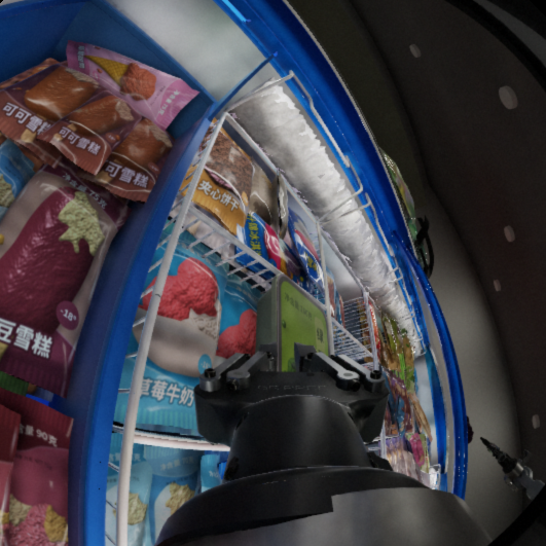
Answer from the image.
L/R offset from the gripper to the pink ice cream packet at 160,103: left by 0.164 metres
tool tip to the pink ice cream packet at 160,103 along axis: 0.077 metres
fingertip distance (pixel 317,301): 0.146 metres
fingertip plane to pixel 119,81: 0.031 metres
range to pixel 164,99 from gripper tips: 0.348 metres
up/down move to align with the pink ice cream packet at 160,103 (tool frame): up by 0.295 metres
